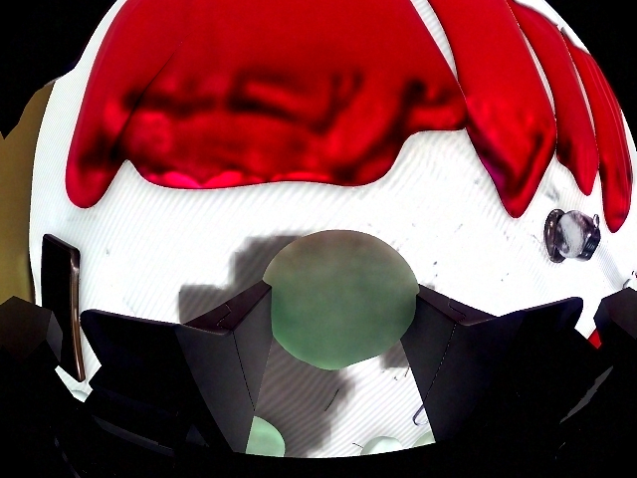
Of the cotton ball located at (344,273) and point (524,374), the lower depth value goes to point (524,374).
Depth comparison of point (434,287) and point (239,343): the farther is point (434,287).
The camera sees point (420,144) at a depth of 18 cm.
